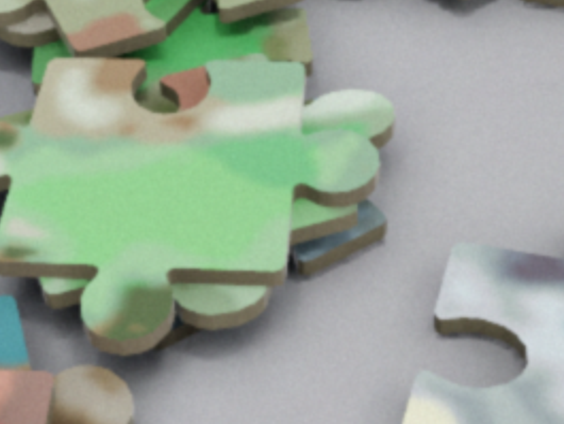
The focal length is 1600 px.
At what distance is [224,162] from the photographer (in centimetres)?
13.6

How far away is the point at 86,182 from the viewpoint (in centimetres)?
13.5

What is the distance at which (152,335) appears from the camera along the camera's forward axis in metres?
0.122

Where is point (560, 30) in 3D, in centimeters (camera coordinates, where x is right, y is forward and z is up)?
(2.8, 16.2, 1.8)

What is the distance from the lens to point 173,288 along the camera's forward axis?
128 millimetres

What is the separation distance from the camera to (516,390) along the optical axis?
12.5cm

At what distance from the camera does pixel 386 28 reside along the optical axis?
0.536 feet

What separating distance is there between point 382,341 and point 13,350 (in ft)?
0.098

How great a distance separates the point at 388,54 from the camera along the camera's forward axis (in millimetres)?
160

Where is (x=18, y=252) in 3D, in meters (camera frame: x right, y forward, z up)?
(-0.021, 0.129, -0.003)

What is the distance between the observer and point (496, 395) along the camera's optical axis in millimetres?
125

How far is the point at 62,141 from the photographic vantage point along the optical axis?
5.47 inches

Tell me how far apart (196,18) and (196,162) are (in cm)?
2.7

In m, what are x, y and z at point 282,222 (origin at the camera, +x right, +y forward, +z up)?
(0.000, 0.131, -0.001)
